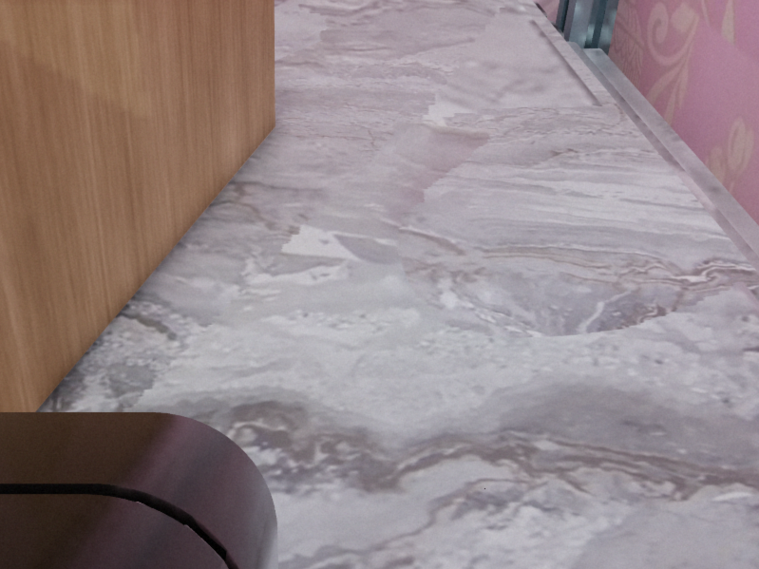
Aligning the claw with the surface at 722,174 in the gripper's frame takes 0.181 metres to the right and 0.045 metres up.
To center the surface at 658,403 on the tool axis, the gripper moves 0.090 metres to the right and 0.019 metres down.
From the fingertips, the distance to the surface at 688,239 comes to 0.279 metres.
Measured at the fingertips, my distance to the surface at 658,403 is 0.196 metres.
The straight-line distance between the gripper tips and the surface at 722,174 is 0.427 metres.
